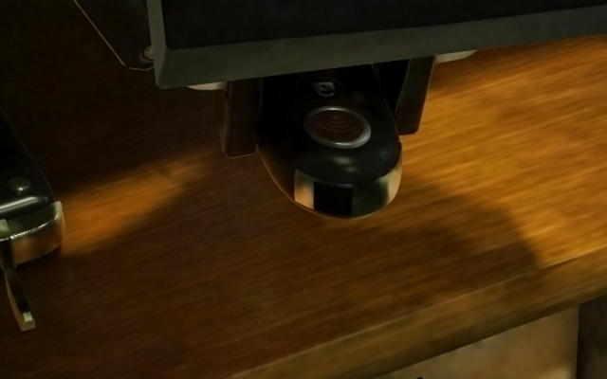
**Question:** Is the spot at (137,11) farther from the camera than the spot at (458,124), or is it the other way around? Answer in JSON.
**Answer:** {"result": "spot at (458,124)"}

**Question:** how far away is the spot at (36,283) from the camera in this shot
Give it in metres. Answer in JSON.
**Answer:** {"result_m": 0.485}

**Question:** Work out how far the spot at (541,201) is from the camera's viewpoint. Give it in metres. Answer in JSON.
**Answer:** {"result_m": 0.507}

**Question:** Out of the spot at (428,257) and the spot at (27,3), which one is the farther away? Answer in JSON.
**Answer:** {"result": "spot at (27,3)"}

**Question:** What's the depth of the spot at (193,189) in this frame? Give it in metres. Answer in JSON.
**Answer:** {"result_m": 0.518}

